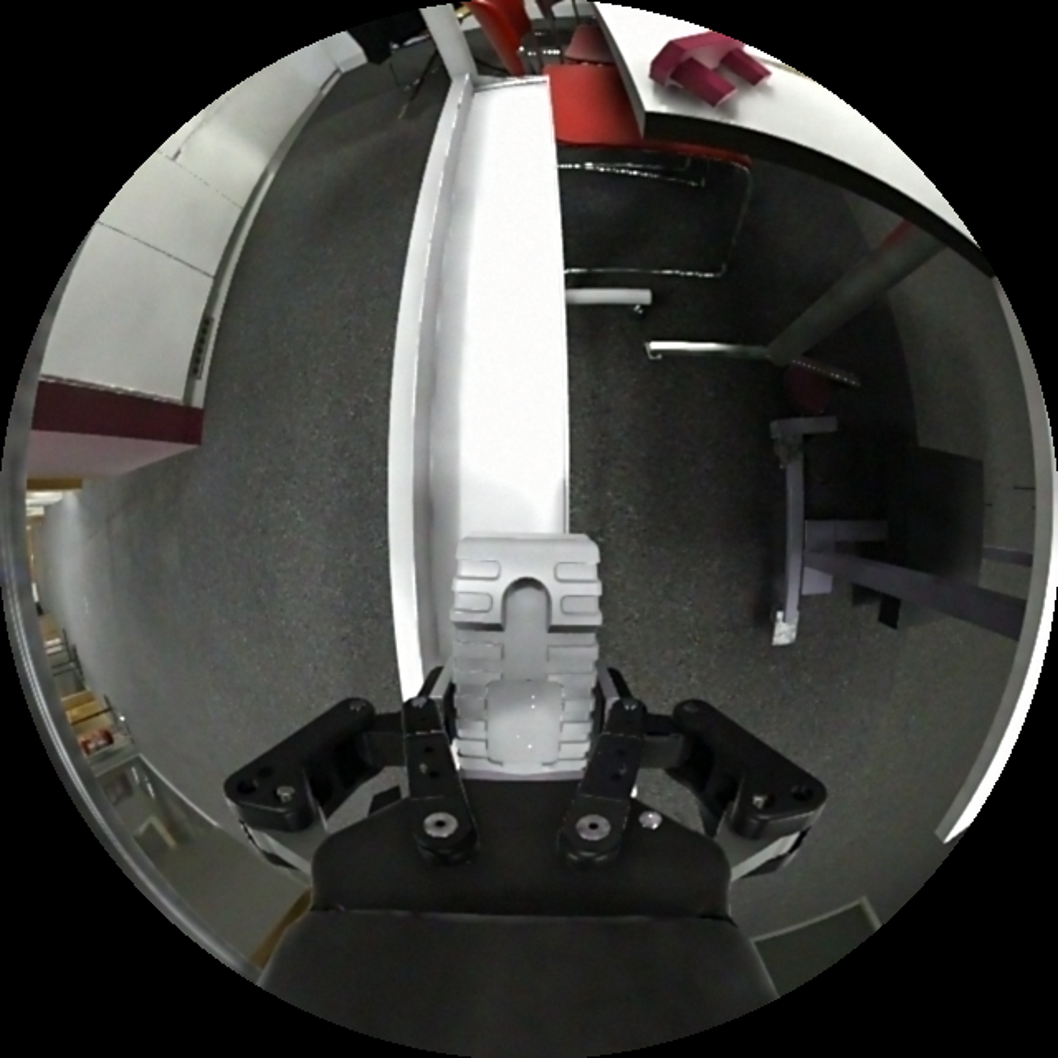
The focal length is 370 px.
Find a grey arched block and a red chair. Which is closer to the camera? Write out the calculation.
Grey arched block: pixel (538, 597), depth ≈ 13.2 cm
Red chair: pixel (587, 118), depth ≈ 39.2 cm
Compare the depths: 13.2 < 39.2
Closer: grey arched block
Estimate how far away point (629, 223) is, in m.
0.794
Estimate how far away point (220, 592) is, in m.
1.130
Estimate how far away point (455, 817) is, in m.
0.053
